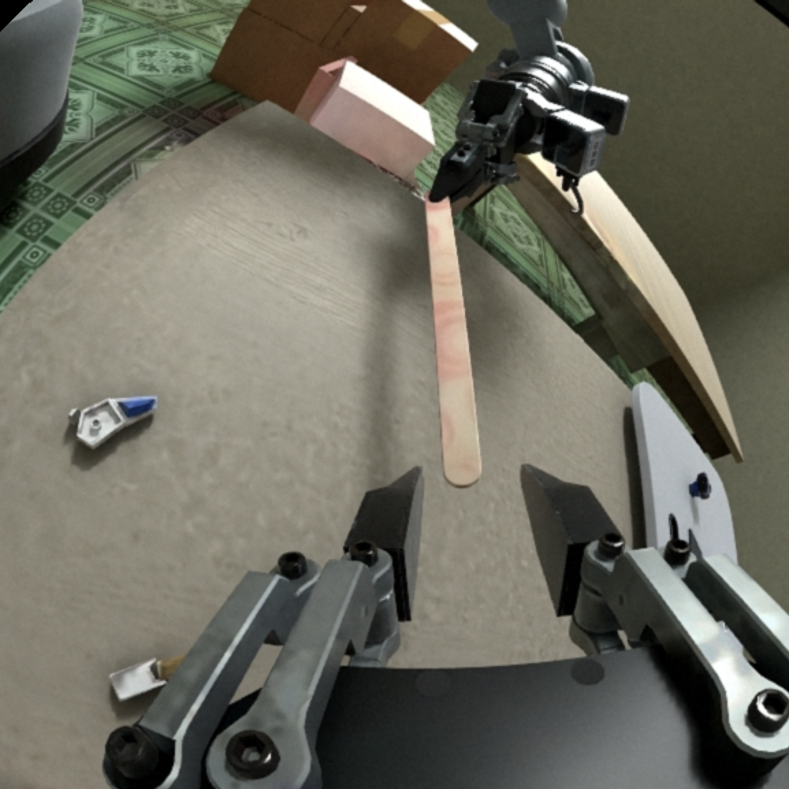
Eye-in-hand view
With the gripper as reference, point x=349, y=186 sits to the left.
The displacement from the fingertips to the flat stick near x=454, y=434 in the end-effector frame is 0.006 m to the left, 0.007 m up and 0.021 m forward.
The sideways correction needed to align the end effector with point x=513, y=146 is 0.043 m to the right.
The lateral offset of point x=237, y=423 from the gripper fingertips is 0.090 m to the left.
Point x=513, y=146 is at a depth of 0.262 m.
